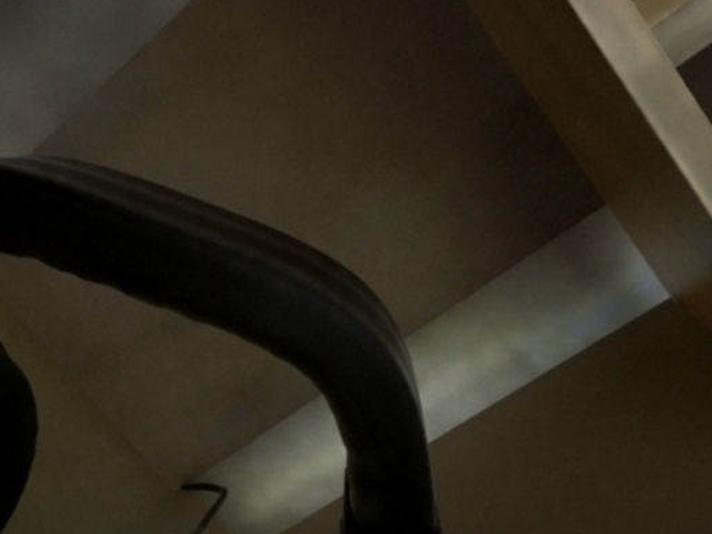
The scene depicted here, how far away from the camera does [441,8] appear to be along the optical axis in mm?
428

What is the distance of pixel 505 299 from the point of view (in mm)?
526

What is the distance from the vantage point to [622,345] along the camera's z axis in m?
0.44

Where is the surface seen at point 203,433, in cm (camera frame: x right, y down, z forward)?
(-13.7, 14.9, 54.6)

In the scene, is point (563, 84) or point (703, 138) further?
point (563, 84)

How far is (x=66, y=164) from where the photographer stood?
14.1 centimetres

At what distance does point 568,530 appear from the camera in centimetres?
32.3

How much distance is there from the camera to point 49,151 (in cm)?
49.3

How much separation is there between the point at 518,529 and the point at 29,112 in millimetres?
512

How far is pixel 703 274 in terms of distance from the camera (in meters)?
0.30

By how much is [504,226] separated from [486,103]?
93 millimetres

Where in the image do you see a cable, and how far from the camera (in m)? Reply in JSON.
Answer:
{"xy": [206, 518], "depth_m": 0.444}

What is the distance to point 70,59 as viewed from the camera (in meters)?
0.52

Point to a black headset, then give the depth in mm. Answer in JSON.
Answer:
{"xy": [233, 260], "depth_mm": 118}

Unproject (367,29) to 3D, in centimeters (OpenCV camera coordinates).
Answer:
(0.8, -17.2, 43.8)

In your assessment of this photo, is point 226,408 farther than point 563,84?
Yes

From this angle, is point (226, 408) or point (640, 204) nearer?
point (640, 204)

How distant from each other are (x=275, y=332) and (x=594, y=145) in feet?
0.91

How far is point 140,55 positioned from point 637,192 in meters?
0.37
